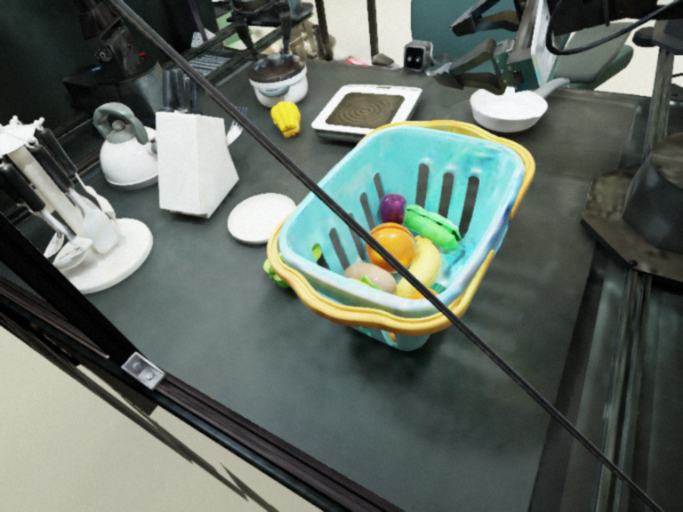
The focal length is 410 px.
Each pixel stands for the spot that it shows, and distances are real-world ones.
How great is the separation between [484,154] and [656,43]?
589 mm

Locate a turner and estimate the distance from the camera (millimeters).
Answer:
(96, 223), 523 millimeters

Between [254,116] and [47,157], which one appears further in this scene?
[254,116]

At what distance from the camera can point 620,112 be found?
65.6 centimetres

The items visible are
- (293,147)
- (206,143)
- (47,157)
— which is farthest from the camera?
(293,147)

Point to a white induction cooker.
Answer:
[376,111]

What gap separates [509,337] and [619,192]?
25.2 cm

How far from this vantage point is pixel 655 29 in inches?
30.34

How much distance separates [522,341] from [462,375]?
2.92 inches

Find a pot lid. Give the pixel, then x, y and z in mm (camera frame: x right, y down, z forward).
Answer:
(262,73), at (-150, -348, 777)

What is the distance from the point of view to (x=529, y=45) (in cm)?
40.6

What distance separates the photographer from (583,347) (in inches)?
15.92

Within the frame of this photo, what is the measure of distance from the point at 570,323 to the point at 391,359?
18.8 cm

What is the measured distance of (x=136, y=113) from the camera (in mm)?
800

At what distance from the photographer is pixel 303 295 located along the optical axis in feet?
1.087

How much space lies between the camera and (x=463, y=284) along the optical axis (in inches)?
12.40

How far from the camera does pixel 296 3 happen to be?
1111mm

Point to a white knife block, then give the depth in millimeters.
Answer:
[184, 150], 567 millimeters

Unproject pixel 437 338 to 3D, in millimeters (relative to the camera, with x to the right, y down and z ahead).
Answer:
(102, 87, 431)

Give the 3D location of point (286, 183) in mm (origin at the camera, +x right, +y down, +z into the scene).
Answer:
(-87, -115, 647)

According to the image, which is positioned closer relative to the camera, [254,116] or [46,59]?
[254,116]
